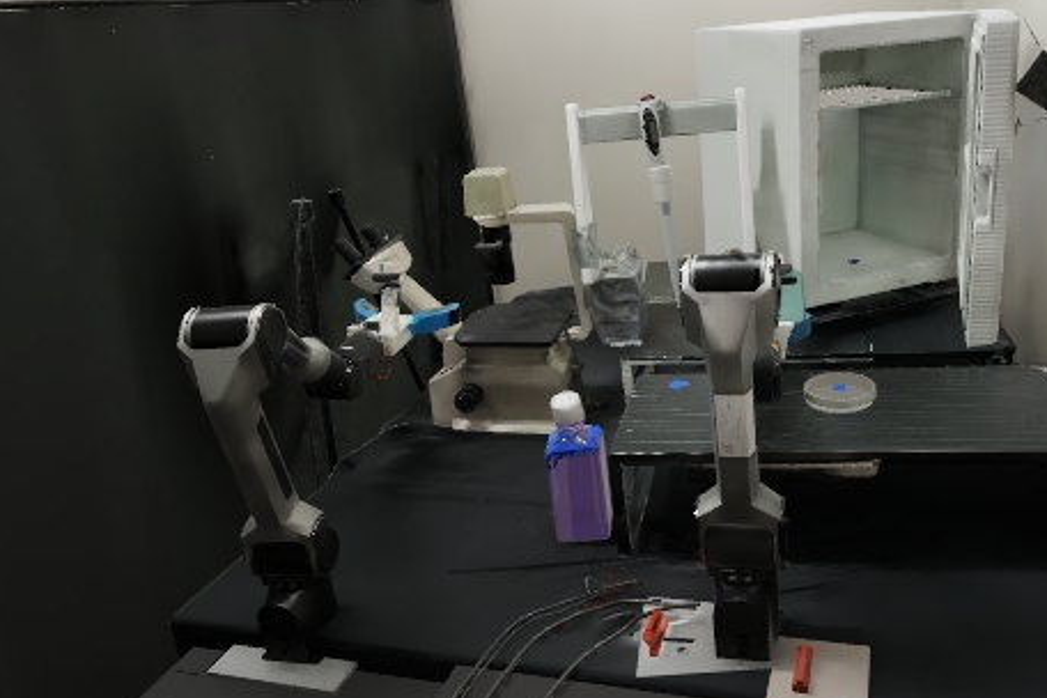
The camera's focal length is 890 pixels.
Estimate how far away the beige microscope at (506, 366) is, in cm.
159.6
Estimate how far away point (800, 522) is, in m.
1.207
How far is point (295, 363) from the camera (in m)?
1.114
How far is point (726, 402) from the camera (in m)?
0.879
